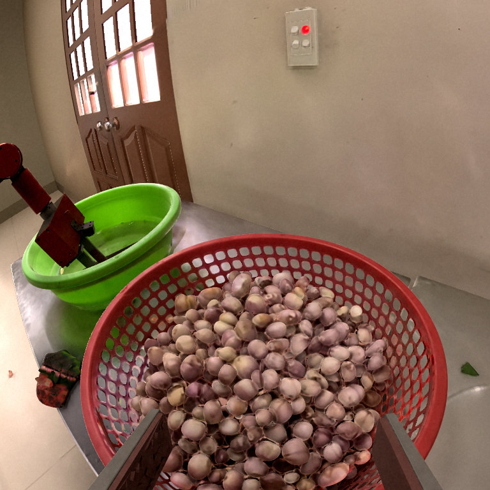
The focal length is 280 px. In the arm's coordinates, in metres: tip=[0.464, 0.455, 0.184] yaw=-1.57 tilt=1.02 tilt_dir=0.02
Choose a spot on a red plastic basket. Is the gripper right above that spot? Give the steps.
Red plastic basket: pixel (92, 406)
Where the gripper would land: (288, 485)
Offset right in the image ~ -0.179 m
Offset up in the image ~ 0.038 m
Image right, in the arm's axes = (cos(yaw), sin(yaw)) = (cos(-1.57), sin(-1.57)) = (0.001, -1.000)
Image up, in the arm's axes = (-sin(yaw), cos(yaw)) = (1.000, 0.001)
Move = offset right * image right + offset up * image up = -0.179 * (0.001, -1.000) + 0.038 * (1.000, 0.001) = (0.038, 0.179) m
Target = tip + move = (0.464, 0.455) + (0.038, 0.179) = (0.502, 0.634) m
Distance to move = sqrt(0.038**2 + 0.179**2) = 0.183 m
Lined up (within 0.02 m)? 0.183 >= 0.02, so no
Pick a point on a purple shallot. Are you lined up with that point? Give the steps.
Purple shallot: pixel (192, 371)
Where the gripper would land: (288, 485)
Offset right in the image ~ -0.099 m
Offset up in the image ~ 0.112 m
Image right, in the arm's axes = (cos(yaw), sin(yaw)) = (cos(-1.57), sin(-1.57)) = (0.001, -1.000)
Image up, in the arm's axes = (-sin(yaw), cos(yaw)) = (1.000, 0.001)
Move = offset right * image right + offset up * image up = -0.099 * (0.001, -1.000) + 0.112 * (1.000, 0.001) = (0.112, 0.099) m
Target = tip + move = (0.464, 0.455) + (0.112, 0.099) = (0.576, 0.554) m
Distance to move = sqrt(0.112**2 + 0.099**2) = 0.149 m
Lined up (within 0.02 m)? 0.149 >= 0.02, so no
